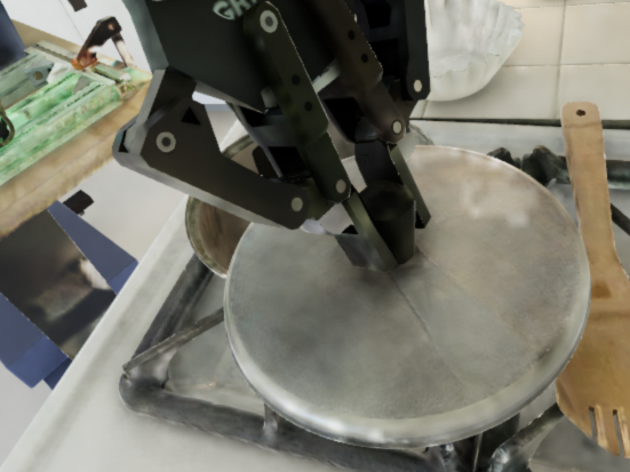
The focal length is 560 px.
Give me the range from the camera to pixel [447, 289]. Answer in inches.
8.6 inches
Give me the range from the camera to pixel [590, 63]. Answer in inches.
19.7 inches
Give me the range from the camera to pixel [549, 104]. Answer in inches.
18.6 inches
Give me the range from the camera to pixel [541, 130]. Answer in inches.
18.1 inches
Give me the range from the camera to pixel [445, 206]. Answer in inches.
9.9 inches
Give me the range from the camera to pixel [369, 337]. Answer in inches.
8.4 inches
